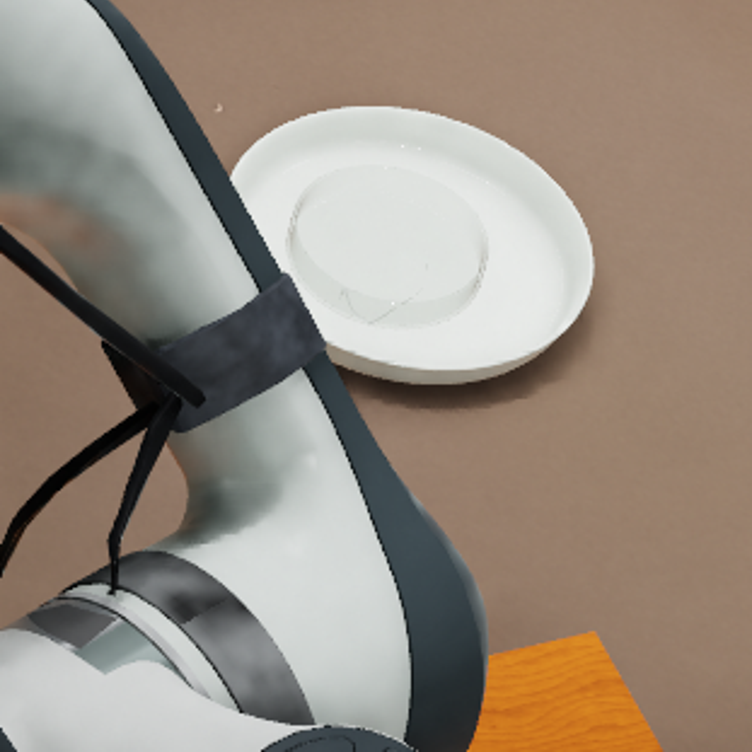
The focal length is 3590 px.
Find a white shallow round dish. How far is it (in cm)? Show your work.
Location: (361, 264)
Opposite edges: (290, 222), (483, 271)
Size in pixels = sqrt((483 - 290)**2 + (271 - 222)**2) = 199 px
Real size ~ 10.1 cm
Distance from the camera = focal length * real size / size in pixels = 3590 * 10.1 / 199 = 182.2 cm
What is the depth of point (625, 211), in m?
1.851
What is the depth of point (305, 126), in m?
1.803
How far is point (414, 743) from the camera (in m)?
1.003
